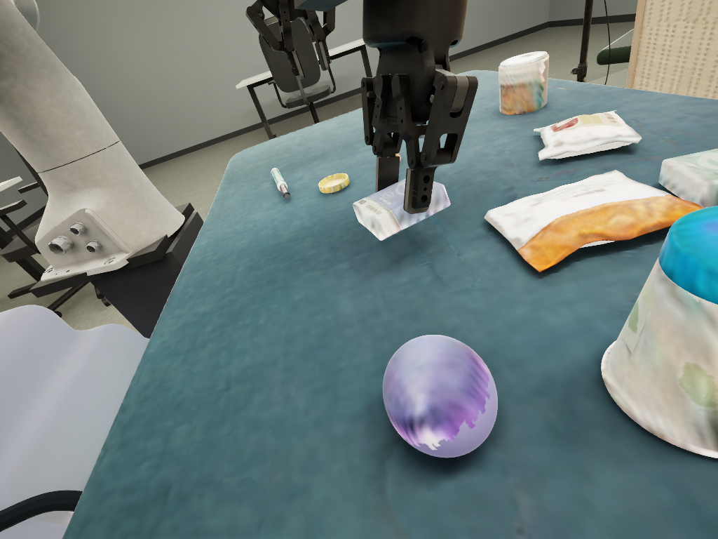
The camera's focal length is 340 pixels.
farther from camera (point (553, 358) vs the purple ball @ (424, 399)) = point (553, 358)
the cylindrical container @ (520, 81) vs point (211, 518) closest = point (211, 518)
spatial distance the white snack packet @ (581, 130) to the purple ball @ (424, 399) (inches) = 15.2
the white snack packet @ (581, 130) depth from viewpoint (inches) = 15.0
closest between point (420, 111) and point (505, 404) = point (505, 404)
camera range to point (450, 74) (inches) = 8.9
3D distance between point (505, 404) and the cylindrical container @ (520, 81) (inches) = 20.3
